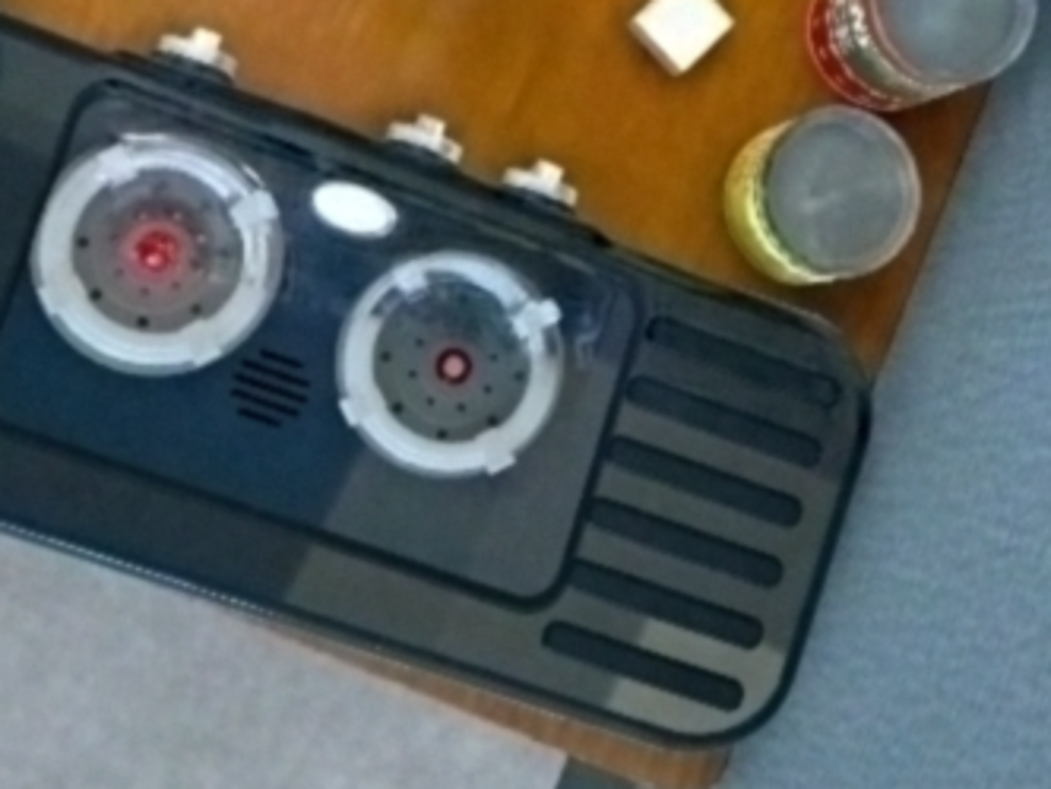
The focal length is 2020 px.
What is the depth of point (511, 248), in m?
0.769
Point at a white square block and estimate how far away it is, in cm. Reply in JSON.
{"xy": [682, 36], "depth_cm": 82.0}
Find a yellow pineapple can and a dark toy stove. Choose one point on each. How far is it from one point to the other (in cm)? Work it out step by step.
Yellow pineapple can: at (843, 166), depth: about 79.5 cm
Dark toy stove: at (112, 362), depth: about 73.0 cm
Offset across the image: about 27.9 cm
Depth offset = 79.5 - 73.0 = 6.5 cm
Total distance = sqrt(offset across the image^2 + depth offset^2) = sqrt(27.9^2 + 6.5^2) = 28.6 cm
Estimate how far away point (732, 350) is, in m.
0.780
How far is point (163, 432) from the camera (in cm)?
73.2
